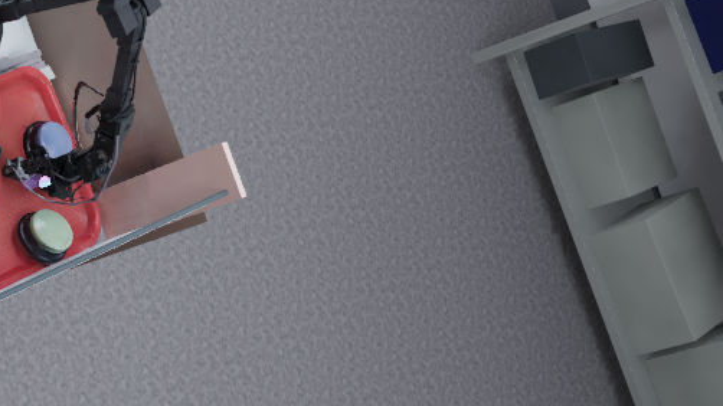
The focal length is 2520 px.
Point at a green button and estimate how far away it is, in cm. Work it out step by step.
Pixel: (51, 248)
Edge pixels: (24, 215), (64, 255)
Size in pixels = √((64 - 24)² + (255 - 215)²) = 57 px
True size ≈ 8.8 cm
Depth = focal length × true size / size in pixels = 2520 × 8.8 / 57 = 389.1 cm
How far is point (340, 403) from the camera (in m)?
5.50
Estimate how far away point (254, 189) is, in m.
5.51
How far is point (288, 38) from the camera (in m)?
5.76
